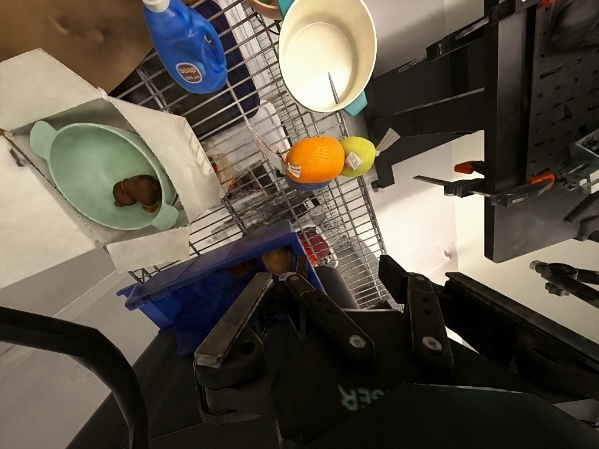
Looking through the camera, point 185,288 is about 0.432 metres away.
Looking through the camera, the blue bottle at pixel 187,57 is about 0.223 metres away.
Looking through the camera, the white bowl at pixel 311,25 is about 0.264 metres away.
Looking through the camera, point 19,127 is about 0.191 metres away.
